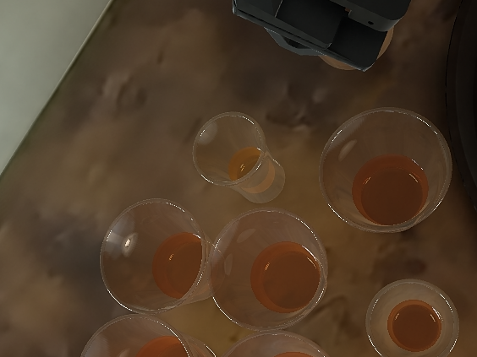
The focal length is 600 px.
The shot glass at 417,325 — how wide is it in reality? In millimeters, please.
roughly 44 millimetres
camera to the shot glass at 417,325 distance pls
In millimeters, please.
roughly 327 millimetres
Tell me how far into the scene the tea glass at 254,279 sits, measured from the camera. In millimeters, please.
roughly 372 millimetres
